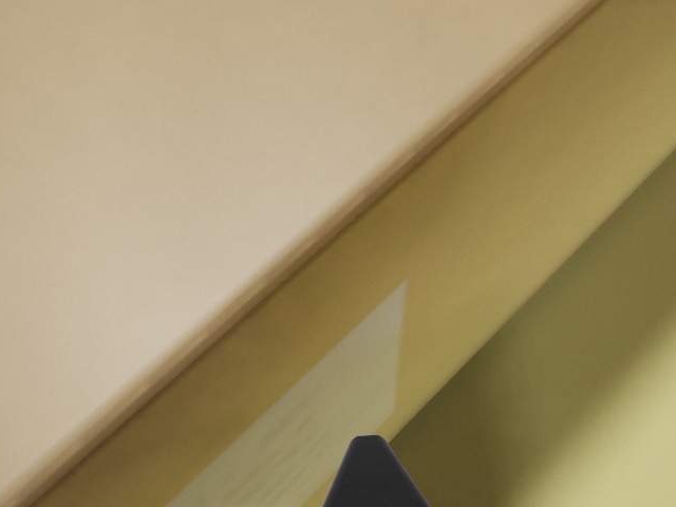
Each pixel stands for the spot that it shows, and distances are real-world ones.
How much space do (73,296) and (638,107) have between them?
5.32 inches

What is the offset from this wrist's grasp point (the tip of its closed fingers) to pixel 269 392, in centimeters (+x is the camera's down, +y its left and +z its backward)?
(-1.2, 1.5, 0.4)

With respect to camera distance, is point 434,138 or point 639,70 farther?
point 639,70

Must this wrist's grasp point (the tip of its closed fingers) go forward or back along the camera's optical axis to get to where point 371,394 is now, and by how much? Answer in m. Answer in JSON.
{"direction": "forward", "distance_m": 0.047}

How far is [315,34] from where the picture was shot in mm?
100

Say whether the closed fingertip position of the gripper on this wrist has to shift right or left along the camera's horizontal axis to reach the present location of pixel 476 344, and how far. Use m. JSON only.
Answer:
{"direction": "right", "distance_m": 0.037}

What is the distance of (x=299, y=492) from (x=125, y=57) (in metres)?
0.110

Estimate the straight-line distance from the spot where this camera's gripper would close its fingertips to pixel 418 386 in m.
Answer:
0.085

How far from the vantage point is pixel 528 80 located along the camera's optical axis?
0.102m

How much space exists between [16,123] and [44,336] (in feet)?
0.102

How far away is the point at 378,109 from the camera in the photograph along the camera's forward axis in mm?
93

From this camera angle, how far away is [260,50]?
99 millimetres

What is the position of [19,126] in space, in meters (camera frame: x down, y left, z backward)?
(-0.016, 0.041, -0.095)

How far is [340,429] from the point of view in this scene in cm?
15.9

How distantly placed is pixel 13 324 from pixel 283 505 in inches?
3.97

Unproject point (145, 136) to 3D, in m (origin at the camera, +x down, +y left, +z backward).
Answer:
(-0.015, 0.024, -0.093)

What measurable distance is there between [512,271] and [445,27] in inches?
3.89

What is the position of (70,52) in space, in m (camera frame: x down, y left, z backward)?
(-0.028, 0.037, -0.100)

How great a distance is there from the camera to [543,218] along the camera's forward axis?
17.1 centimetres

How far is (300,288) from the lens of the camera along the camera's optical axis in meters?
0.090

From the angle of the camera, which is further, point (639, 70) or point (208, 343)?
point (639, 70)

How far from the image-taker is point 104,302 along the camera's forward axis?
83 millimetres

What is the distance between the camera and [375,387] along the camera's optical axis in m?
0.157

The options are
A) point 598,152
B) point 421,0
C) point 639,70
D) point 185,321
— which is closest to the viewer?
point 185,321

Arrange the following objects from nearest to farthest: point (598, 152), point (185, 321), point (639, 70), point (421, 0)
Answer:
point (185, 321), point (421, 0), point (639, 70), point (598, 152)
